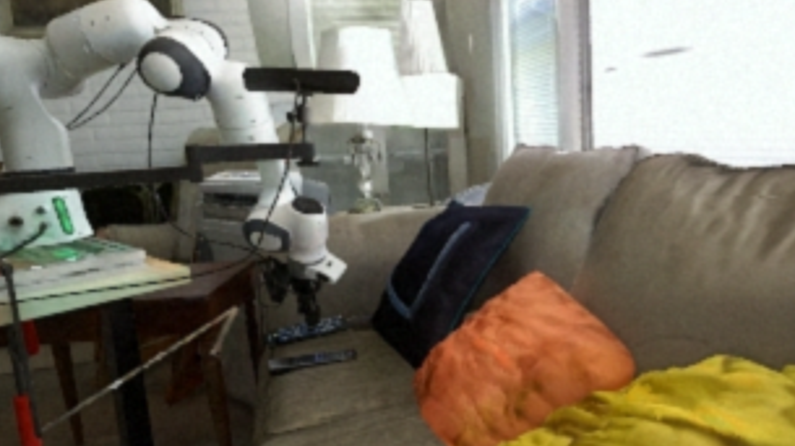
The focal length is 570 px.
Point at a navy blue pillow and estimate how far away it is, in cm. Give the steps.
Pixel: (452, 238)
Endpoints: (393, 346), (486, 206)
Apparent size = sqrt((486 - 393)**2 + (346 - 206)**2) = 168 px
Real size ~ 37.4 cm
Depth = focal length * real size / apparent size = 570 * 37.4 / 168 = 126.9 cm
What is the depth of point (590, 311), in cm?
96.7
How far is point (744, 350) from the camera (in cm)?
66.2
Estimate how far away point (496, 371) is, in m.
0.895
